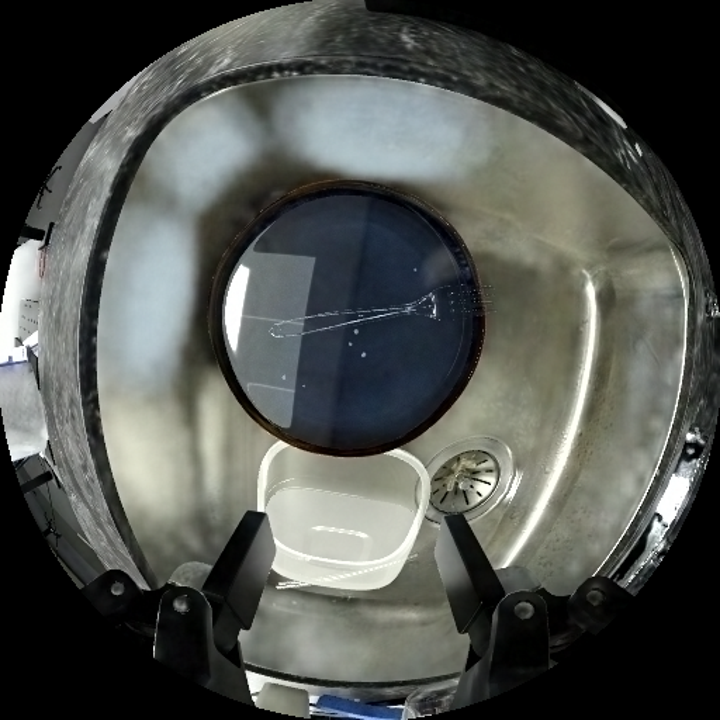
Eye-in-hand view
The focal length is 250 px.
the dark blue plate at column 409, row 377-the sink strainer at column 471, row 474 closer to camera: The dark blue plate.
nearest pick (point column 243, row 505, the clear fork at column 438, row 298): The clear fork at column 438, row 298.
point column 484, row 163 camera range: 0.111 metres.
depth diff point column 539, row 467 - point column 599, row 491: 0.078 metres.
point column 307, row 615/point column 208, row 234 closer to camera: Point column 208, row 234.
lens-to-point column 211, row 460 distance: 0.205 metres.
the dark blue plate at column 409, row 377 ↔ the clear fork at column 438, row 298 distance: 0.062 metres.
